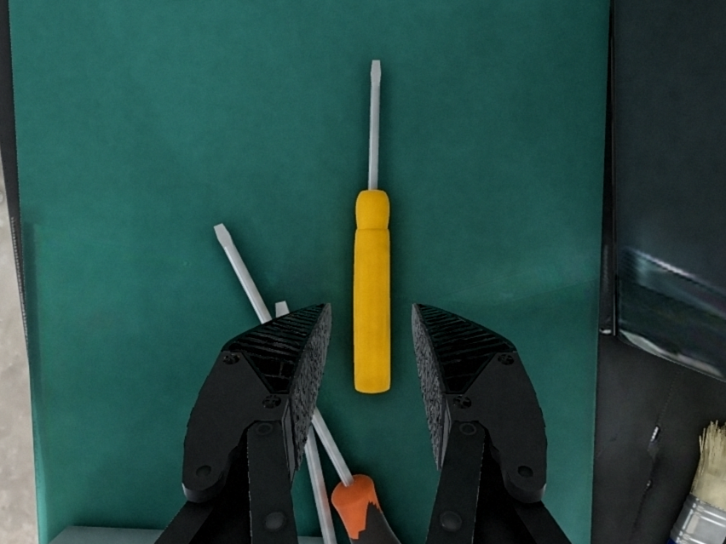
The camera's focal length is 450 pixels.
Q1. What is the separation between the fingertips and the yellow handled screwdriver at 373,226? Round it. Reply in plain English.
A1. Straight-line range from the fingertips to the yellow handled screwdriver at 373,226: 5 cm.

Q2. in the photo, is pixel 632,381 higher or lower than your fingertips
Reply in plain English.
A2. In the photo, pixel 632,381 appears lower than the fingertips.

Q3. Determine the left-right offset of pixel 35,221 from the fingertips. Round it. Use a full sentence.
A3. Compared with the fingertips, pixel 35,221 sits off to the side by 18 cm to the left.

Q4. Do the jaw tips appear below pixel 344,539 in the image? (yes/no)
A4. No.

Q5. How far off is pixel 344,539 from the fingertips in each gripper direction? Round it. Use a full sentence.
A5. To touch pixel 344,539, the robot must shift its gripper 2 cm to the left, 15 cm down and 1 cm forward.

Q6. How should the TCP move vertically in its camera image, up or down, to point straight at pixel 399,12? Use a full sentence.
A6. In the wrist camera frame, the gripper points at pixel 399,12 by going up.

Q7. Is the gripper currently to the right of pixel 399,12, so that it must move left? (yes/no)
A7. No.

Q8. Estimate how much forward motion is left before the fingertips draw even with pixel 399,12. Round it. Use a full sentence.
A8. The axial distance from the jaws to pixel 399,12 is 10 cm.

